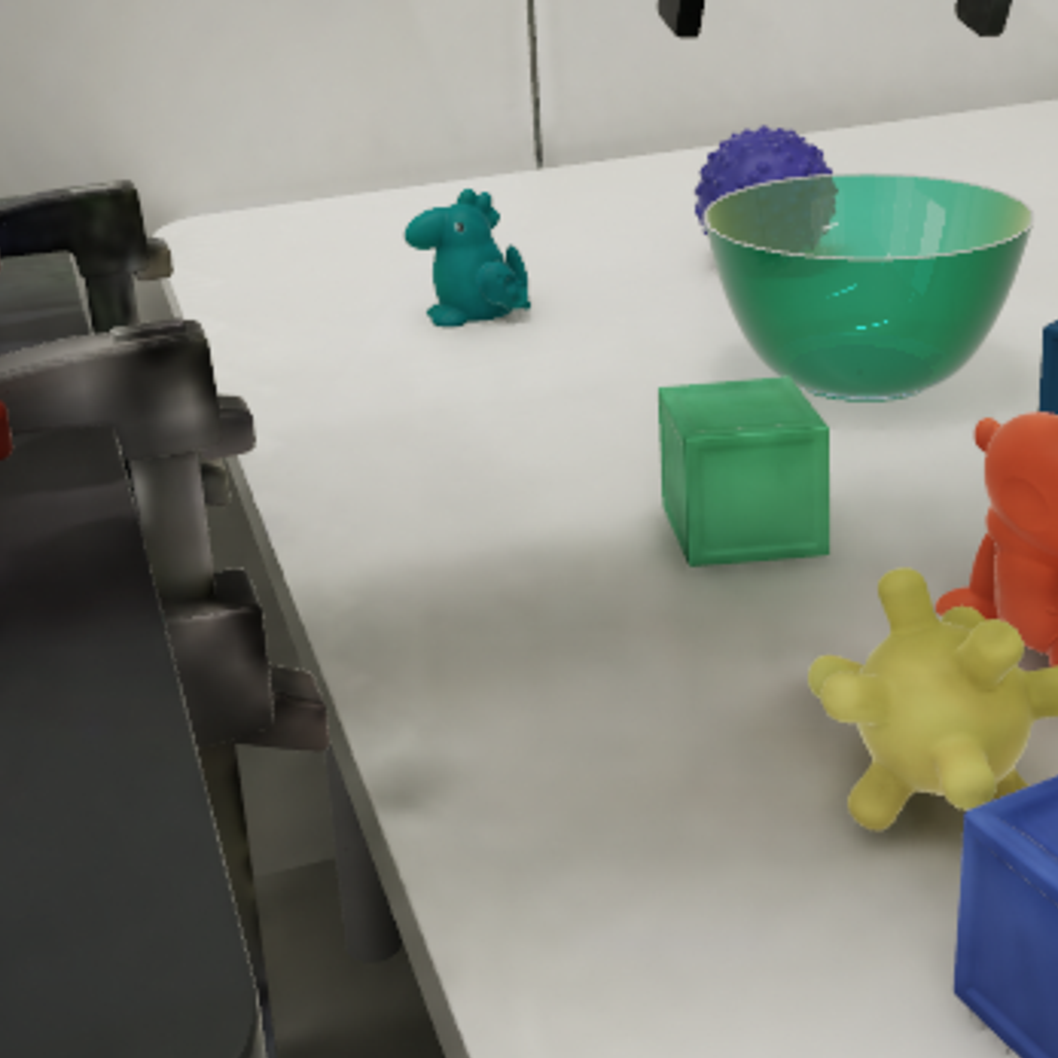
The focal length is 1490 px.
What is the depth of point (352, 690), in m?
0.509
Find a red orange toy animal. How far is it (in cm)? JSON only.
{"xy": [1056, 458], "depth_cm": 47.1}
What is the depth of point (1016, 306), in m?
0.818
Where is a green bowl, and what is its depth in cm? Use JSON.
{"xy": [846, 242], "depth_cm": 78.3}
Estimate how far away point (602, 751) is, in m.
0.467
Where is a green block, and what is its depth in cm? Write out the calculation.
Position in the image: (742, 504)
Edges: (738, 381), (752, 561)
Size in the image = √((752 - 738)² + (561 - 381)²) = 181 px
Real size ≈ 7.3 cm
Distance = focal length × real size / size in the image = 1490 × 7.3 / 181 = 60.1 cm
